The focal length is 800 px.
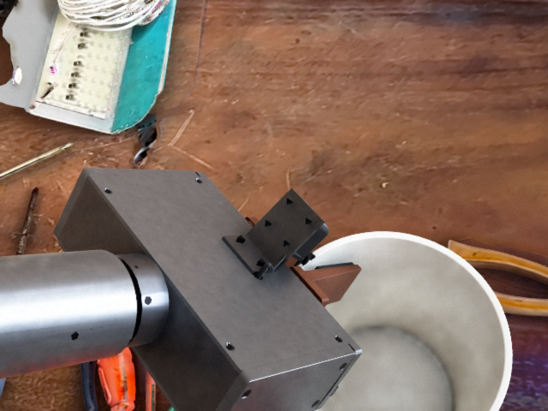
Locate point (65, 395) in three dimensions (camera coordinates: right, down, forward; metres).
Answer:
(-0.170, 0.154, 0.653)

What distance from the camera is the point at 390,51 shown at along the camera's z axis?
801 mm

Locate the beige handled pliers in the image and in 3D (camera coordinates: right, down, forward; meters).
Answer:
(488, 257), at (0.178, 0.043, 0.666)

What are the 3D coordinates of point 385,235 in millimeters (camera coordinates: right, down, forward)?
(65, 17, 468)

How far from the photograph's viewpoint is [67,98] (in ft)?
2.539

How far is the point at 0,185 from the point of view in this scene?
0.758 meters

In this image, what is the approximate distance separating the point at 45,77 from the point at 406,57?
354 millimetres

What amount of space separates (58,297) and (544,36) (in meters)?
0.631

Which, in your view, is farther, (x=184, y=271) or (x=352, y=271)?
(x=352, y=271)

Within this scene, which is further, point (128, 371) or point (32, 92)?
point (32, 92)

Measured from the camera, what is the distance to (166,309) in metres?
0.358

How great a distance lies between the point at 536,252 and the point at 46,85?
0.480 meters

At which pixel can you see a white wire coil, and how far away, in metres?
(82, 19), 0.799 metres

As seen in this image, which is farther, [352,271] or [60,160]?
[60,160]

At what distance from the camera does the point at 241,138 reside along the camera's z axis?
763 millimetres

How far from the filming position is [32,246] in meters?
0.723

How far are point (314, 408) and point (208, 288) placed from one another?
87 mm

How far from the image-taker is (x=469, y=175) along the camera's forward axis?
2.376 ft

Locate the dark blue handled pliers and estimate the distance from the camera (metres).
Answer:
(89, 396), 0.636 metres

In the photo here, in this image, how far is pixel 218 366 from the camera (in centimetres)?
33.8
